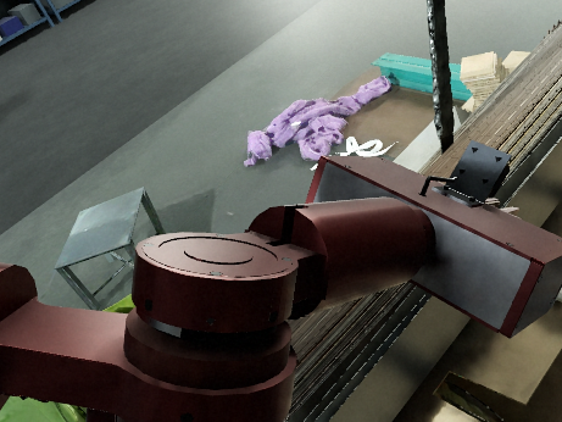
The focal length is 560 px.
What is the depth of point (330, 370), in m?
0.408
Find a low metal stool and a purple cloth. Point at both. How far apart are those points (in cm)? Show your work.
Low metal stool: pixel (105, 236), depth ≈ 165.1 cm
Purple cloth: pixel (305, 129), depth ≈ 203.3 cm
Gap across the image ≈ 69.4 cm
Depth gap = 203.3 - 165.1 = 38.2 cm
Distance = √(gap across the image² + depth gap²) = √(69.4² + 38.2²) = 79.2 cm
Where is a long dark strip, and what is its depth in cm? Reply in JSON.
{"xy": [437, 14], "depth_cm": 50.2}
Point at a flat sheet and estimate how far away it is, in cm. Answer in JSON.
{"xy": [328, 410], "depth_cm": 39.0}
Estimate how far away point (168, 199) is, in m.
2.087
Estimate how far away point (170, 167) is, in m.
2.288
